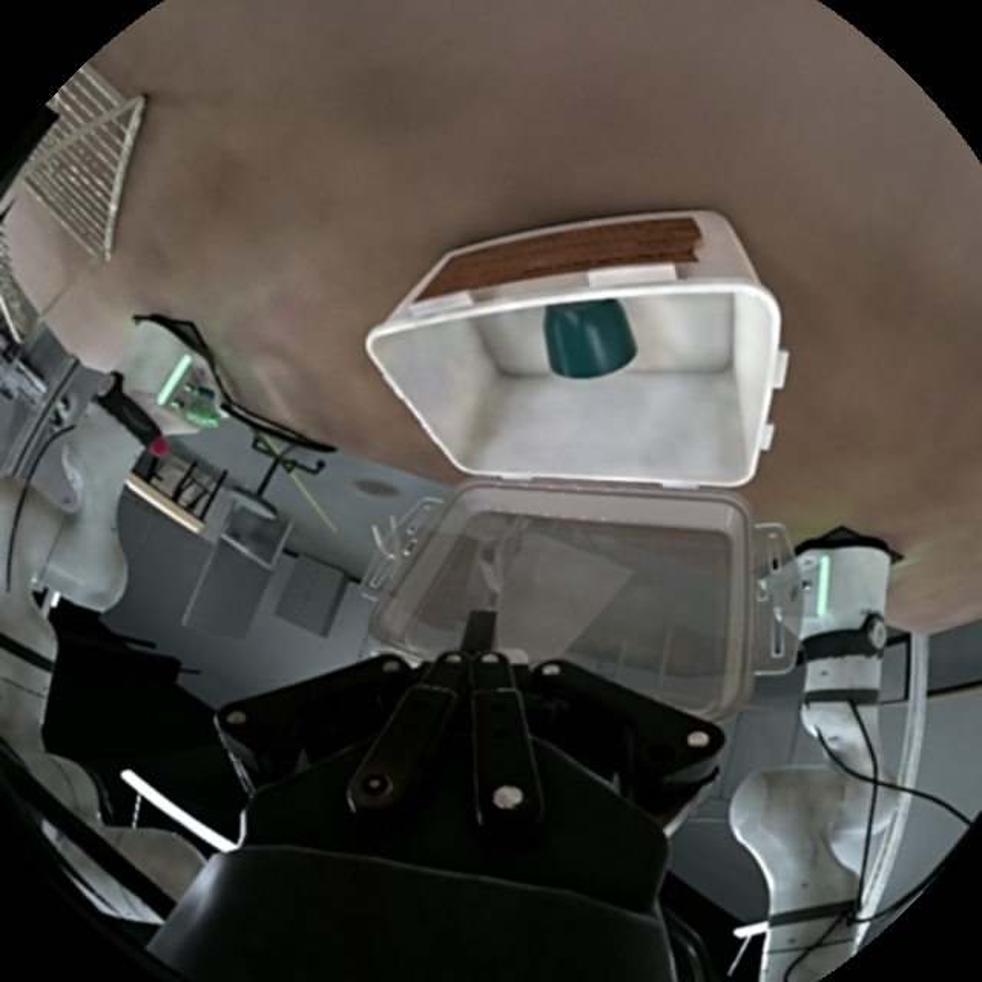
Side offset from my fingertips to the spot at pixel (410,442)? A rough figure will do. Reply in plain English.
Centering the tool tip on the spot at pixel (410,442) calls for a sideways translation of 0.13 m left.

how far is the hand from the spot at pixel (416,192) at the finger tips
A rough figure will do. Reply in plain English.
Right now, the spot at pixel (416,192) is 0.27 m from the gripper tips.

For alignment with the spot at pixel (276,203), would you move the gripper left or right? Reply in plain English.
In the photo, the spot at pixel (276,203) is found to the left of the gripper.

